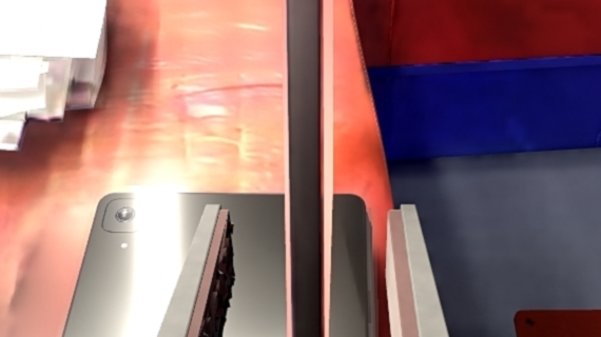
How much lateral travel brings the tool tip in line with pixel <269, 172>? Roughly is fine. Answer in a sentence. My estimate is 0.04m to the left.
Left or right of the gripper: pixel <26, 45>? Answer in a sentence. The answer is left.
Is pixel <68, 57> positioned to the left or right of the gripper in this frame? Tell me briefly. Left, I think.
